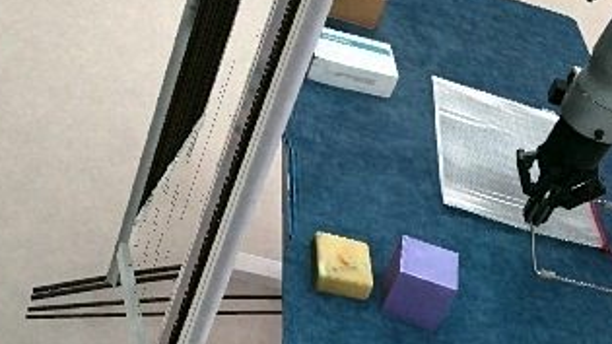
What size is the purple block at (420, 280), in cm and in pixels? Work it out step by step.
True size ≈ 9.8 cm
Edge pixels: (406, 322), (433, 245)
Apparent size = √((433 - 406)² + (322 - 245)²) = 82 px
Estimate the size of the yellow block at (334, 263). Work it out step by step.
True size ≈ 7.3 cm
Edge pixels: (311, 259), (370, 271)
Apparent size = √((370 - 311)² + (271 - 259)²) = 60 px
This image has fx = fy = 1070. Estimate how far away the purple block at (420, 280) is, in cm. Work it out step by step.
Distance from the camera = focal length · true size / apparent size = 1070 · 9.8 / 82 = 127.9 cm
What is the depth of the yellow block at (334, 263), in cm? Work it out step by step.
Distance from the camera = focal length · true size / apparent size = 1070 · 7.3 / 60 = 130.2 cm
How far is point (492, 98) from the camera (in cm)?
176.8
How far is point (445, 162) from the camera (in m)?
1.57
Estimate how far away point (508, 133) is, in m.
1.69
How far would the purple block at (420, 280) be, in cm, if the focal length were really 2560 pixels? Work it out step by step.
Distance from the camera = focal length · true size / apparent size = 2560 · 9.8 / 82 = 306.0 cm
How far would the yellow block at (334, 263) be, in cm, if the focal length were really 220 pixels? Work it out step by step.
Distance from the camera = focal length · true size / apparent size = 220 · 7.3 / 60 = 26.8 cm
